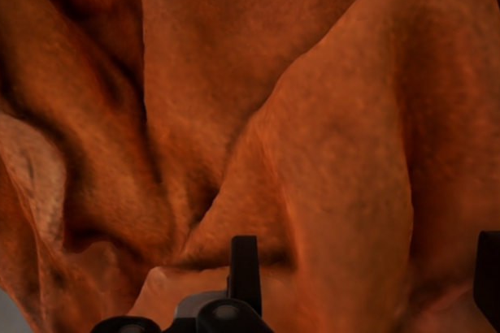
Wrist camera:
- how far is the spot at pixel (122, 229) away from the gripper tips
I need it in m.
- Around 0.117 m.
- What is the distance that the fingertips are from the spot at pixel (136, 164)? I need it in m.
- Around 0.094 m.
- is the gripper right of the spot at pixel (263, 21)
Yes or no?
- Yes.
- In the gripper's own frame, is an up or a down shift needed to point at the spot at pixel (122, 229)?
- Down.
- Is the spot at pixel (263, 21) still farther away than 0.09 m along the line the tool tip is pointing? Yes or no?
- No.
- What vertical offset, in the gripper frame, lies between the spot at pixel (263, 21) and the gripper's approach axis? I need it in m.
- Up 0.062 m.
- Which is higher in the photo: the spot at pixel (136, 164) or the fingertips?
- The spot at pixel (136, 164).
